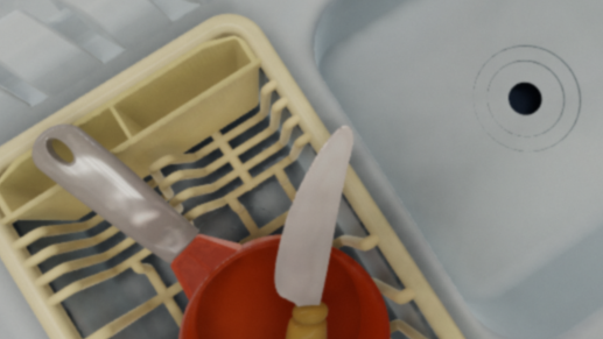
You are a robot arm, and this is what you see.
<question>How far would I have to move to get from point (491, 237) to the yellow dish rack located at (179, 83) in a straight line? Measure in m.</question>
<answer>0.179</answer>
<question>How long would a straight line from the toy knife located at (296, 247) to point (95, 326) be? Measure in m.</question>
<answer>0.093</answer>
<question>Distance, point (583, 228) to point (360, 47)? Measure in m.</question>
<answer>0.155</answer>
<question>Which has the larger distance to the camera, point (360, 47) or the toy knife located at (296, 247)?</question>
<answer>point (360, 47)</answer>
<question>Point (531, 104) and point (207, 204): distance? Measure in m.</question>
<answer>0.204</answer>
<question>What's the depth to the yellow dish rack located at (179, 83)? Measure in m.</question>
<answer>0.189</answer>
<question>Which of these is closer to the viewer: point (491, 237) or point (95, 326)?</question>
<answer>point (95, 326)</answer>
<question>From where this photo was taken, how far away is point (583, 228)? Measure in m.</question>
<answer>0.244</answer>
